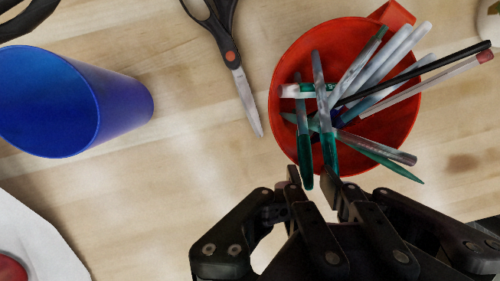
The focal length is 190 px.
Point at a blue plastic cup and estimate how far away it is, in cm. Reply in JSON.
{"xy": [46, 89], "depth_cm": 17.2}
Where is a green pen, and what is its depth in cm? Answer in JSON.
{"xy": [380, 158], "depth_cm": 17.8}
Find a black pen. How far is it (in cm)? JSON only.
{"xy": [351, 99], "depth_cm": 18.6}
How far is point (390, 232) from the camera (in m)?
0.080
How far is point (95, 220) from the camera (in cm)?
26.9
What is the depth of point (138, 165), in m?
0.252
